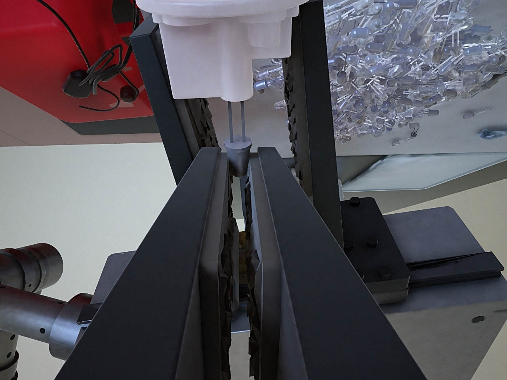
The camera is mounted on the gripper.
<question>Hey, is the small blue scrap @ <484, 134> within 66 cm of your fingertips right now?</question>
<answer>Yes</answer>
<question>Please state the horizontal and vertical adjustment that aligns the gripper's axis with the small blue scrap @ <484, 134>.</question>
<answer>25.5 cm right, then 4.3 cm down</answer>
